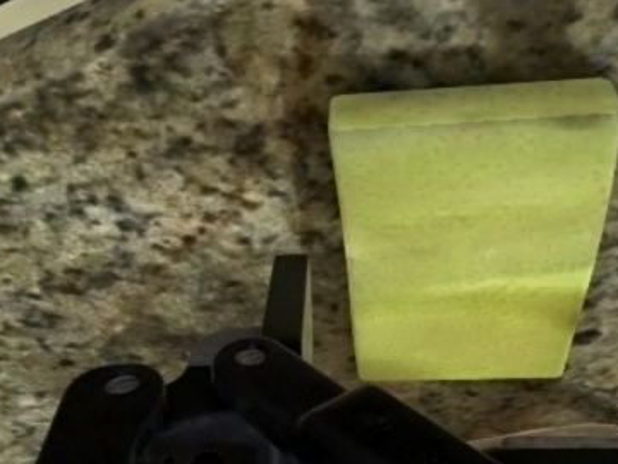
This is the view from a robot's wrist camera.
Query: is the yellow green sponge thinner than 30 mm across
Yes or no?
Result: No
Query: Tell me the distance from the camera to the yellow green sponge.
Result: 186 mm or so.
